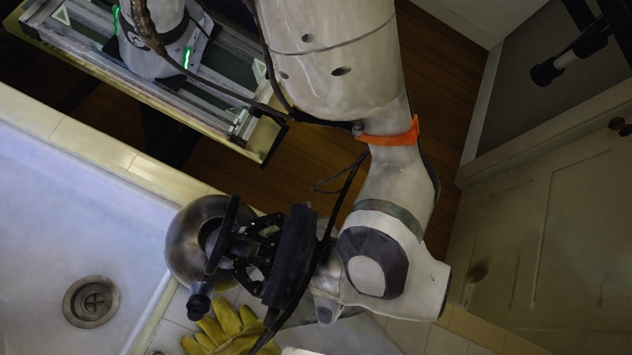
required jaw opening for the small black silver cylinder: 3.8 centimetres
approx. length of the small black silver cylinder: 6.7 centimetres
